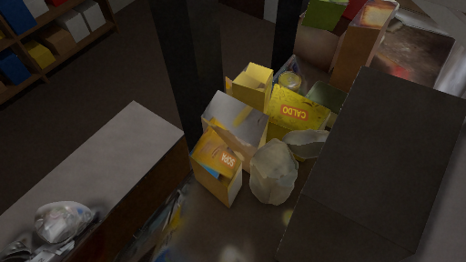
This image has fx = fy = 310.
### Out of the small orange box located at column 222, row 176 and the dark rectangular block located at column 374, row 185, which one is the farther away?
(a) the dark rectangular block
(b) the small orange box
b

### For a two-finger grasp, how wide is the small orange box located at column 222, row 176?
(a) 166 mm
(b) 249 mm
a

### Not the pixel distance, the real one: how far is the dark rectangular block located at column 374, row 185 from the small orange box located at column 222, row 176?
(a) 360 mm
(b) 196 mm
a

